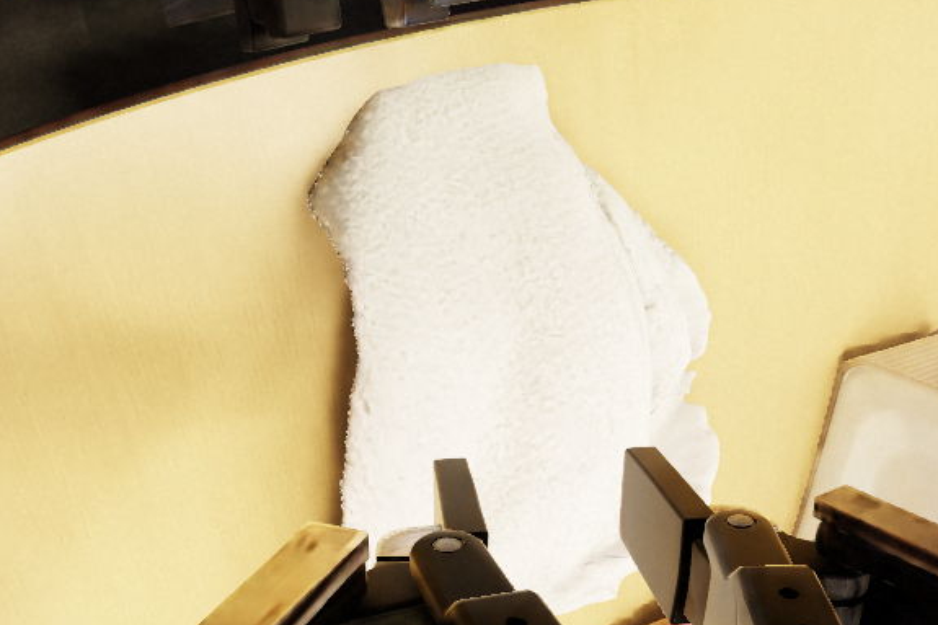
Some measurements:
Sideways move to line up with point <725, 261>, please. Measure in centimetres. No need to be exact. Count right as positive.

12

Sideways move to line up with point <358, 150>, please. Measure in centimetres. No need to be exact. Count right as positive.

-4

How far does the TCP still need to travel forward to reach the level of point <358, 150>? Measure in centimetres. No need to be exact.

8

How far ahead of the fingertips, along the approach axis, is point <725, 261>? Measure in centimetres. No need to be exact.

20

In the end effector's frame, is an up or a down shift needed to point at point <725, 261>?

up

